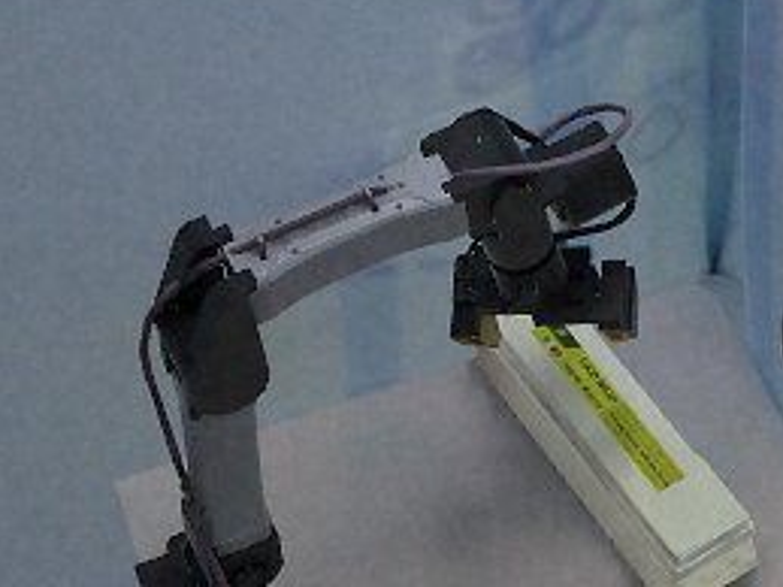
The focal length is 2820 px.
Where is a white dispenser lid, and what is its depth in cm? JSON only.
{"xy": [642, 476], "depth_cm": 237.5}
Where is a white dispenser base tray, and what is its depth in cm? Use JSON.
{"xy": [527, 406], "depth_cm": 249.0}
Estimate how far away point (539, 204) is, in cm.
216.9
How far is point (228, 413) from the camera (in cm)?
214.2
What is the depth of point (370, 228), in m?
2.106
